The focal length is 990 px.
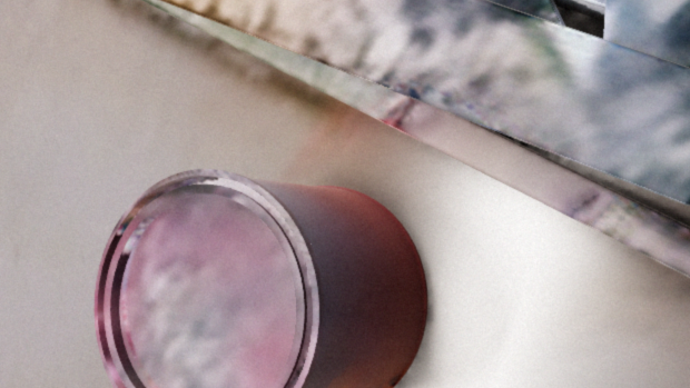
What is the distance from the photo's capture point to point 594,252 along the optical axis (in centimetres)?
34.5

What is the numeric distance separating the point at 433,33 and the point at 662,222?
0.098 m

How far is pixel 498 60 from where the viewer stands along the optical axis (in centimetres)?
31.9

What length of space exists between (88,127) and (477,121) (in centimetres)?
21.9

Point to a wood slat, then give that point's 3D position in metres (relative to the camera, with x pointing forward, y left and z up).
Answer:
[384, 21], at (0.340, -0.014, 0.059)

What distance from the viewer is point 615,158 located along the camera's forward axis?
298 millimetres

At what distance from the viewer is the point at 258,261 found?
0.316 meters

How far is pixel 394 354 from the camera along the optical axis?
1.170 ft

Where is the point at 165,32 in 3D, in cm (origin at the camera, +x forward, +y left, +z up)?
(44.6, 8.1, 7.3)

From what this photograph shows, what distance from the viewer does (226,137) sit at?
42.6cm

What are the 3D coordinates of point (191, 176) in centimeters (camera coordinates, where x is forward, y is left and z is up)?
(32.8, 5.1, 0.6)

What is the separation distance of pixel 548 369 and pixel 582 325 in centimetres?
2.1

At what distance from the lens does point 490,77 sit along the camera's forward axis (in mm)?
320

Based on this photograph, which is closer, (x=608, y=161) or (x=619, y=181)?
(x=608, y=161)

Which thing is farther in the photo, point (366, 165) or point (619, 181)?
point (366, 165)

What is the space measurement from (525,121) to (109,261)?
151 millimetres

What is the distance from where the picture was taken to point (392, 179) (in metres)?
0.385

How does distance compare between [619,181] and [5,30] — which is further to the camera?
[5,30]
